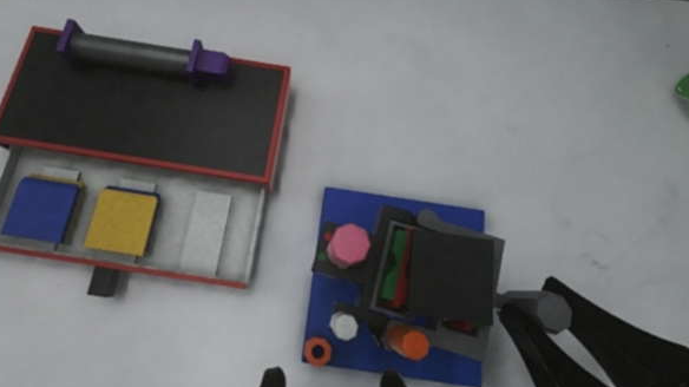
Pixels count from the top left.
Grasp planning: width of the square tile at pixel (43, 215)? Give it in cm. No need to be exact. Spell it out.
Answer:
five centimetres
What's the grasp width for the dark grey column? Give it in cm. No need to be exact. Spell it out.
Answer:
five centimetres
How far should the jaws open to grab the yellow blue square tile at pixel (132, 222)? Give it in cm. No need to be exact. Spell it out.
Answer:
five centimetres
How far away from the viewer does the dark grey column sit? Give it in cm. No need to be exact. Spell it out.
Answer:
twenty-three centimetres
